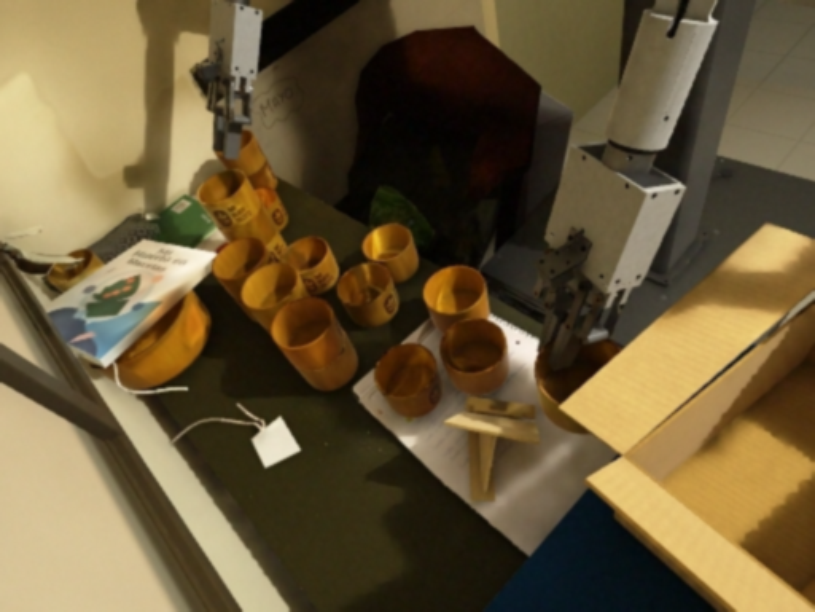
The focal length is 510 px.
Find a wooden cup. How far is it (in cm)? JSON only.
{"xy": [398, 262], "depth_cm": 79.9}
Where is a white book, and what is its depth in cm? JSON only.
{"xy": [145, 294], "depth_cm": 79.3}
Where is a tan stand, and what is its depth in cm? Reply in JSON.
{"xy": [483, 462], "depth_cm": 60.0}
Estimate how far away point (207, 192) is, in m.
0.850
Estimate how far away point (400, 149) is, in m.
1.435
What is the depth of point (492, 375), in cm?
63.3
